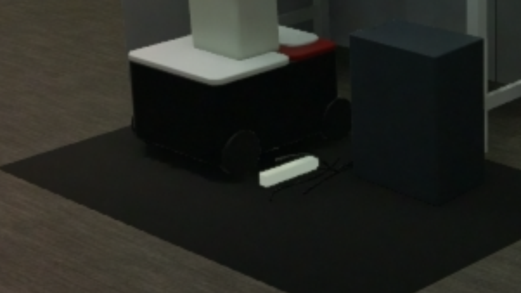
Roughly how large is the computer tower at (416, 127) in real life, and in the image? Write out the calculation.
True span ≈ 47.7 cm
Edges: (416, 22), (416, 199)
Apparent span = 199 - 22 = 177 px
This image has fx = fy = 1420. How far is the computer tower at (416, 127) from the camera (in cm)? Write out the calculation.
Depth = focal length × true span / apparent span = 1420 × 47.7 / 177 = 382.7 cm
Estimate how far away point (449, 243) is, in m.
3.491
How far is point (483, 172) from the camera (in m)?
3.850
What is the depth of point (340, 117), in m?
4.164
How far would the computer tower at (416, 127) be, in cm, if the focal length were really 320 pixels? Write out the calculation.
Depth = focal length × true span / apparent span = 320 × 47.7 / 177 = 86.2 cm
